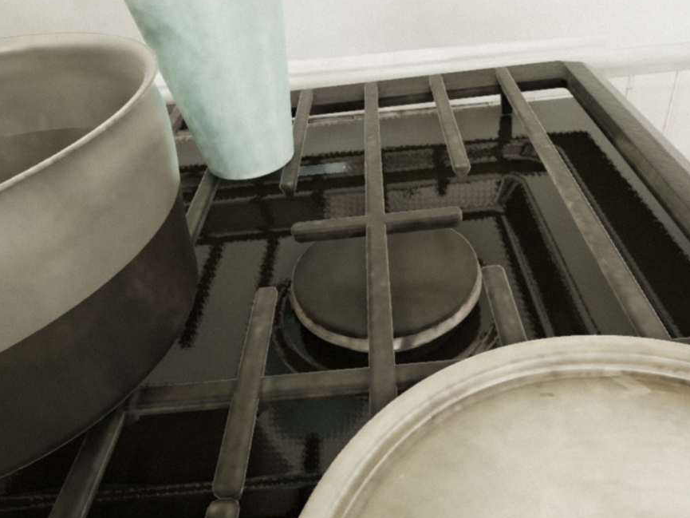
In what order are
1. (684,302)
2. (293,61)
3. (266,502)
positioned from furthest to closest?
(293,61), (684,302), (266,502)

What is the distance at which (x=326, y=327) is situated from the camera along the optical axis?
0.277 m

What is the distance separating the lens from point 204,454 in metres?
0.258

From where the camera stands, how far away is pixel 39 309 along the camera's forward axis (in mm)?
156

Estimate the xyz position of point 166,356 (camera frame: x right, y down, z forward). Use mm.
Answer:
(-100, 55, 314)

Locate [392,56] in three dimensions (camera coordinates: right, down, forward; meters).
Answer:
(0.045, -0.185, 0.506)

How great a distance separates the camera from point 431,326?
26.9 cm

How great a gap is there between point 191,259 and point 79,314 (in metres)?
0.069

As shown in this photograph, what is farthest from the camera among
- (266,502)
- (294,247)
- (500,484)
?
(294,247)

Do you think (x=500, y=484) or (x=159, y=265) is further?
(x=159, y=265)

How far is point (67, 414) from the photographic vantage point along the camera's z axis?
0.182 metres

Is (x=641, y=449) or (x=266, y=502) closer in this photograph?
(x=641, y=449)

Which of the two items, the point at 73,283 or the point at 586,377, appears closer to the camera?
the point at 73,283

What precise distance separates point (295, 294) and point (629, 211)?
0.201m

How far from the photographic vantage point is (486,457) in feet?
0.524

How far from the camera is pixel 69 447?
27.3 cm

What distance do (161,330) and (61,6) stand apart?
0.422 meters

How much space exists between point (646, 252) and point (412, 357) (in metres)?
0.138

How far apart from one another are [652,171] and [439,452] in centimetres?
21.1

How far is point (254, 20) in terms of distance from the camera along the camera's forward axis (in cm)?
28.2

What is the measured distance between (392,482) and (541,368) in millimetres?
66

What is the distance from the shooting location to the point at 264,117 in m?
0.315

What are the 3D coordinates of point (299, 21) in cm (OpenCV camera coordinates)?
(-3.9, -21.0, 49.6)
